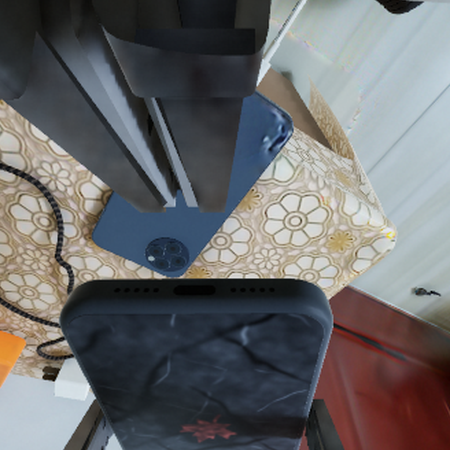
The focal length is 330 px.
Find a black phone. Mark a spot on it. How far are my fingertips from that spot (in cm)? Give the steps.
Where the fingertips would meet: pixel (209, 417), depth: about 13.0 cm
Black phone: pixel (174, 410), depth: about 11.4 cm
Forward = object depth - fingertip depth = 11.4 - 13.0 = -1.6 cm
Right of the fingertips: about -1.1 cm
Down from the fingertips: about -1.2 cm
Straight-line distance = sqrt(forward^2 + right^2 + down^2) = sqrt((-1.6)^2 + (-1.1)^2 + (-1.2)^2) = 2.3 cm
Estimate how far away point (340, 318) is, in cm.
77.6
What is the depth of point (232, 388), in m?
0.105
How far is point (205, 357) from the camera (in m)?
0.094
